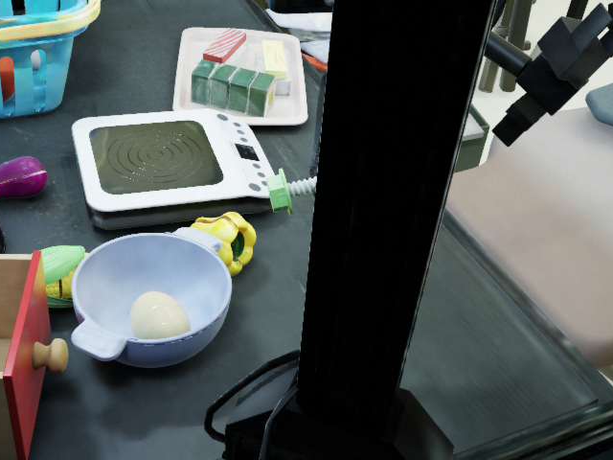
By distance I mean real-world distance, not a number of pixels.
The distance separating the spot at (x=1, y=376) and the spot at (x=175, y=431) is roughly one hundred forty-six millimetres.
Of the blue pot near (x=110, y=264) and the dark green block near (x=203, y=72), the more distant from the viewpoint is the dark green block.
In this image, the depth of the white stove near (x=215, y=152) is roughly eight hundred nineteen millimetres.
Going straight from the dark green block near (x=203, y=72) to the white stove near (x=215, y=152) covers one hundred forty-eight millimetres.
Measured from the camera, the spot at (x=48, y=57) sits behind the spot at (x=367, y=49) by six hundred six millimetres.
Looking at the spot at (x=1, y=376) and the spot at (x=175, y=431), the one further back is the spot at (x=175, y=431).
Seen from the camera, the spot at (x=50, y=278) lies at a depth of six hundred fifty-seven millimetres.
